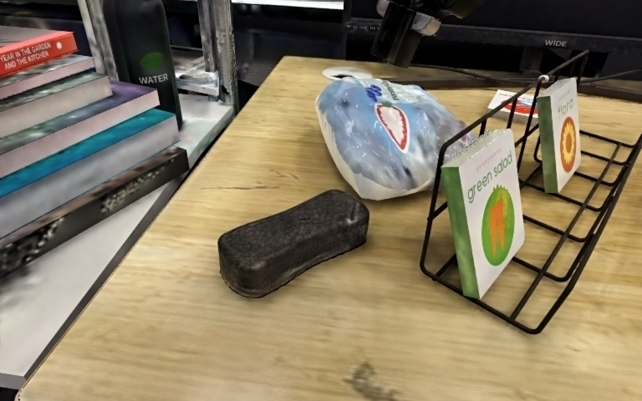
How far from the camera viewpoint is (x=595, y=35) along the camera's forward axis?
676mm

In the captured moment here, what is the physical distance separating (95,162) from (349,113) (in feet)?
0.907

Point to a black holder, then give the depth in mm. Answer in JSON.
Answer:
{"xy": [637, 147], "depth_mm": 412}

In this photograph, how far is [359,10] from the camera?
71.0 cm

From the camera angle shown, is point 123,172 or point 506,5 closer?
point 123,172

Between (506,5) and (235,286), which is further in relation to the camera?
(506,5)

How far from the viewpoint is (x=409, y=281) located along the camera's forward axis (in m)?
0.311

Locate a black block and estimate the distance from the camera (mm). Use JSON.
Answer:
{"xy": [323, 226], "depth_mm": 316}

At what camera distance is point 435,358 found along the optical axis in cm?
25.6

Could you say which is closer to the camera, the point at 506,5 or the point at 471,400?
the point at 471,400

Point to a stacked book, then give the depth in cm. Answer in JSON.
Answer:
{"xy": [84, 173], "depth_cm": 42.5}

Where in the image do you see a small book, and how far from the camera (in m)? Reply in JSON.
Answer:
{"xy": [553, 129], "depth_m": 0.392}

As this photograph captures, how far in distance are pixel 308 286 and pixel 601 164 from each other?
411 mm

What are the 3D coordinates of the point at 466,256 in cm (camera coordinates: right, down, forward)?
(10.0, 3.8, 27.8)

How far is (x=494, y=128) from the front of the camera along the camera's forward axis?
0.568 metres

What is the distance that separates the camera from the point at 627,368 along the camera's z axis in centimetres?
25.6

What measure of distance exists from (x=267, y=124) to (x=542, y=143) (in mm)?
332

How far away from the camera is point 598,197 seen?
0.425 meters

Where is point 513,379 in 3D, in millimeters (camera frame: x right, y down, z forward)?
(117, 109, 246)

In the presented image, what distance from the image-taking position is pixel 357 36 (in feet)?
5.198

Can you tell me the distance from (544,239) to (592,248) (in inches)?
3.69
